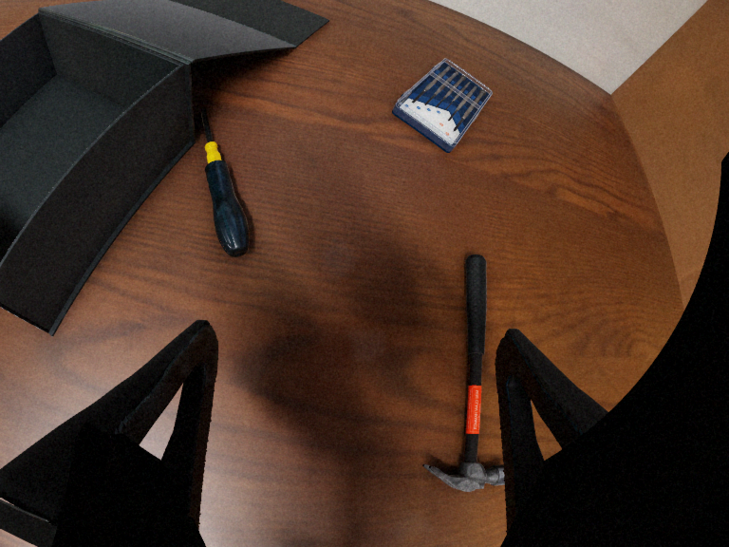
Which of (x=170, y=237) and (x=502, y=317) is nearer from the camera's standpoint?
(x=170, y=237)

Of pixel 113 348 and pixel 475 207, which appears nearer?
pixel 113 348

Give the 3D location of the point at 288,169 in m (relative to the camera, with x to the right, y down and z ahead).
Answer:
(-0.060, -0.082, 0.278)

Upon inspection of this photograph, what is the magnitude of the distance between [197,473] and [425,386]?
185mm

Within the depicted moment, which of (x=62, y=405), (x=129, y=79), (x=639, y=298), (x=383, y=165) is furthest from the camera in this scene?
(x=639, y=298)

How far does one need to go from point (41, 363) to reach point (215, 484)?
14.3 cm

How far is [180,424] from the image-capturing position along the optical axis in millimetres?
95

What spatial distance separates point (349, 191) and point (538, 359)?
224 mm

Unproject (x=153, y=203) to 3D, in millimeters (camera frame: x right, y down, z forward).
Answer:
(-154, -51, 235)

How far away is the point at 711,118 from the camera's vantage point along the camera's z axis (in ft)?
1.170

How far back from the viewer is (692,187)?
1.324 ft

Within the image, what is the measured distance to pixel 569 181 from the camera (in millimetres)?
393

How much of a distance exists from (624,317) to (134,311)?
470mm

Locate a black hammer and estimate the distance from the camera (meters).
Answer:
(472, 469), 0.223 meters

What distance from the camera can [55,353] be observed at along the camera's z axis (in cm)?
17.8

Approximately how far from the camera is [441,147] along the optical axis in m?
0.335

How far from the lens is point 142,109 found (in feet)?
0.587

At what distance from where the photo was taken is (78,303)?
19.5cm
